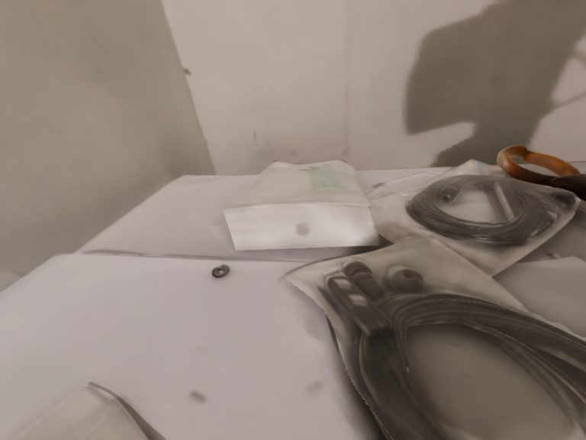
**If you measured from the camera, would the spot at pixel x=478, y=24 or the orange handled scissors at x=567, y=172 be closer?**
the orange handled scissors at x=567, y=172

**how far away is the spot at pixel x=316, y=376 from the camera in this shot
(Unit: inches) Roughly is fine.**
3 in

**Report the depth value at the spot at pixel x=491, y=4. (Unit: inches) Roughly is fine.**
10 in

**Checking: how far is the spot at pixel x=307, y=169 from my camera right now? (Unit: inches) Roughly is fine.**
9 in

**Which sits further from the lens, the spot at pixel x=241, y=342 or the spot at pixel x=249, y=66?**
the spot at pixel x=249, y=66

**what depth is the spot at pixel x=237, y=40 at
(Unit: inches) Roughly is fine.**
11 in

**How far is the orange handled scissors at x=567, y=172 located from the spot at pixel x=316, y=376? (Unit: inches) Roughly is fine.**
7 in

